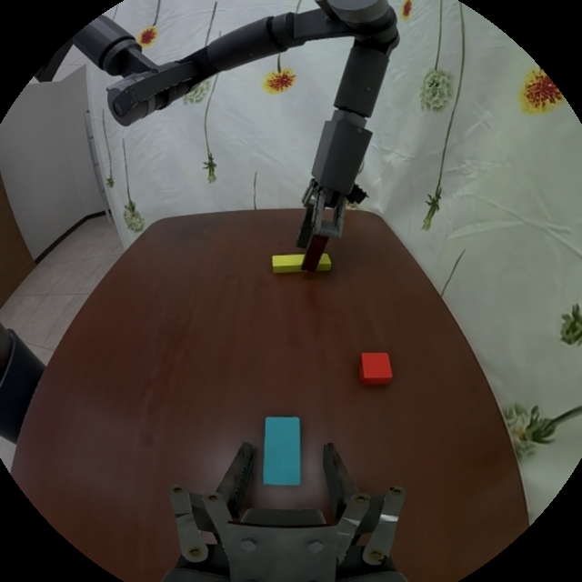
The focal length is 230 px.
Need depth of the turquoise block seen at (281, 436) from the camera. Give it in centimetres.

about 16.1 cm

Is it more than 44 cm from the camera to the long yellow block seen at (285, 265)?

no

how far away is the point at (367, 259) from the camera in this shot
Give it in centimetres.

about 37.9 cm

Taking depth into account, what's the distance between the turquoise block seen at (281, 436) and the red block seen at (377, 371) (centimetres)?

about 10.9 cm

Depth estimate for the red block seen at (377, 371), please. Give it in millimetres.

about 204 mm

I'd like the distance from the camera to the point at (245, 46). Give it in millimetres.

about 166 mm

